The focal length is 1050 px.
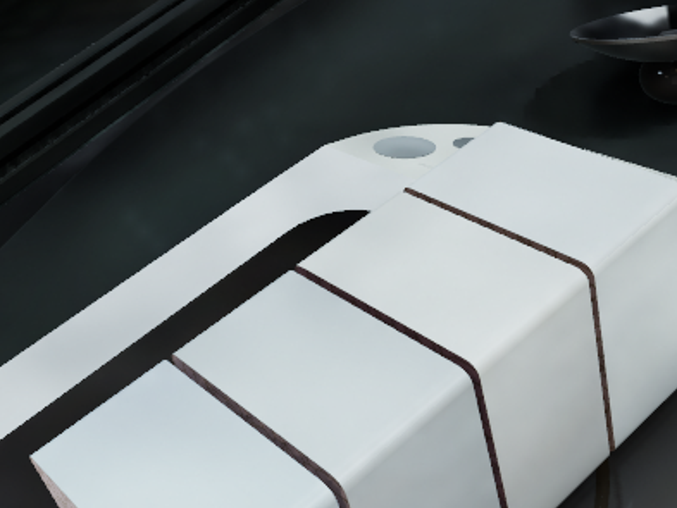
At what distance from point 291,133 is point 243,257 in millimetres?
113

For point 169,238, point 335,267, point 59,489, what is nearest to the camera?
point 59,489

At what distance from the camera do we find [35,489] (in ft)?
0.595

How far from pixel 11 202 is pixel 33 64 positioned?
4.22 inches

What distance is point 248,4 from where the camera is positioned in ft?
1.321

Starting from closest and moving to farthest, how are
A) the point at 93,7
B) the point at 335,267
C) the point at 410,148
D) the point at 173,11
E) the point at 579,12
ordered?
the point at 335,267 → the point at 410,148 → the point at 579,12 → the point at 173,11 → the point at 93,7

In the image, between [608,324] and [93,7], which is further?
[93,7]

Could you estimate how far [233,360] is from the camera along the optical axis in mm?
138

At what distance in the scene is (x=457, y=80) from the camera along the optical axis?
0.329m

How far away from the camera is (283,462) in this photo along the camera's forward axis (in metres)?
0.121

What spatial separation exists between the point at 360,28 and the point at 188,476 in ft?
0.902

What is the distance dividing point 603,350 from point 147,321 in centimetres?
10.1

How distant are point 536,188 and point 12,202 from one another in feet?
0.745

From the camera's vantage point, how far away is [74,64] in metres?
0.362

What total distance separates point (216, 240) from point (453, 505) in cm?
11.0

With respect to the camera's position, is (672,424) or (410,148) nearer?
(672,424)

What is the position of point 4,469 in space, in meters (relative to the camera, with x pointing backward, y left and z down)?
(-0.187, 0.059, 0.038)

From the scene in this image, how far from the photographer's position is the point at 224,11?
401 mm

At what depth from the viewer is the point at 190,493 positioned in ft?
0.397

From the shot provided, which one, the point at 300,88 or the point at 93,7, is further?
the point at 93,7

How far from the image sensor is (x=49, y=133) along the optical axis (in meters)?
0.351

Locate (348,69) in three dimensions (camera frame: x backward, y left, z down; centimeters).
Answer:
(-35.2, -0.3, -6.2)

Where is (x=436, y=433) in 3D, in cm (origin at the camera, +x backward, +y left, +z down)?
(-12.5, -1.2, 2.1)
